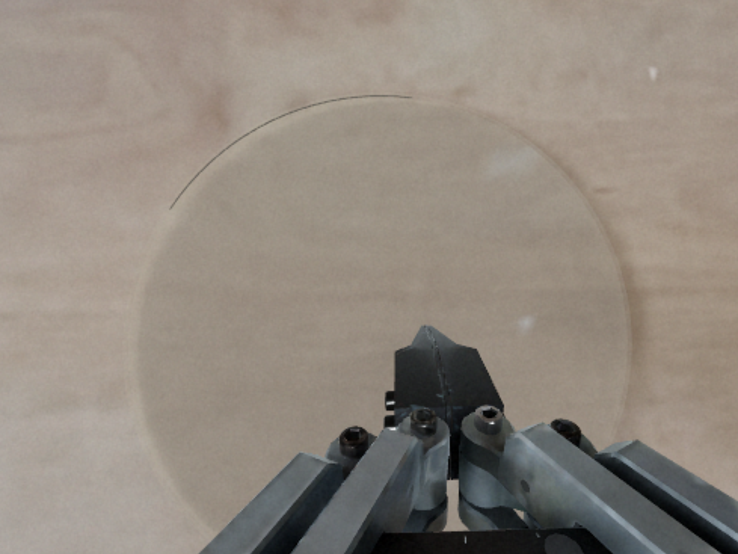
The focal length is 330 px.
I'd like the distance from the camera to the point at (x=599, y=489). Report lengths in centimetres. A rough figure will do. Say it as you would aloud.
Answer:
four centimetres
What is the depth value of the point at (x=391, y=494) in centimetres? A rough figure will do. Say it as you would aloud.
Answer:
four centimetres
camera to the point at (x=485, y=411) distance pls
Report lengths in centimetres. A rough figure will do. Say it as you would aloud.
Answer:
six centimetres
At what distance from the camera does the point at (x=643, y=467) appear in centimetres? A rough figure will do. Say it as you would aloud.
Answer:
four centimetres
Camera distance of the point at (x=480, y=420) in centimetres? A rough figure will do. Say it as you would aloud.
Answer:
six centimetres
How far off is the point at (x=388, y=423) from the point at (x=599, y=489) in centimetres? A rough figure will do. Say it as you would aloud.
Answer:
five centimetres
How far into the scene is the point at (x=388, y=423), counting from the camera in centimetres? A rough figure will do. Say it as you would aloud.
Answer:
eight centimetres
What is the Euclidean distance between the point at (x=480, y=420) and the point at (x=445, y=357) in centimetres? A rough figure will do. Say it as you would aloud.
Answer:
three centimetres
